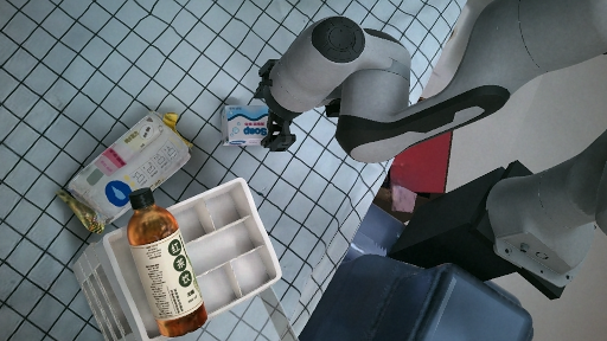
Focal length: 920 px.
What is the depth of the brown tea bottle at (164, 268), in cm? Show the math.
True span: about 17.1 cm
Endpoints: (144, 207), (186, 333)
Span in the image = sqrt((186 - 144)^2 + (333 - 207)^2) = 133 px
Distance from the camera = focal length * true span / span in the image = 920 * 17.1 / 133 = 118.3 cm
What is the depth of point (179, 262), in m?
1.158
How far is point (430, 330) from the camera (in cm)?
154.5
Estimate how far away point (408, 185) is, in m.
2.153
